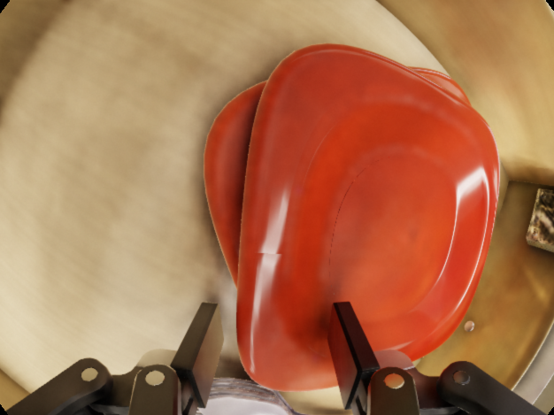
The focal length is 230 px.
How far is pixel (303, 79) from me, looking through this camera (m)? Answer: 0.06 meters
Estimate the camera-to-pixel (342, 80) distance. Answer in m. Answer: 0.07 meters
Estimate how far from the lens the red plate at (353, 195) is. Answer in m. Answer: 0.09 meters
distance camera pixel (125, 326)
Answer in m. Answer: 0.08 meters
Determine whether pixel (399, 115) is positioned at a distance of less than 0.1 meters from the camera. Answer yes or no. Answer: yes
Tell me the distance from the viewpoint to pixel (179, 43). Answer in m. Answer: 0.07 meters
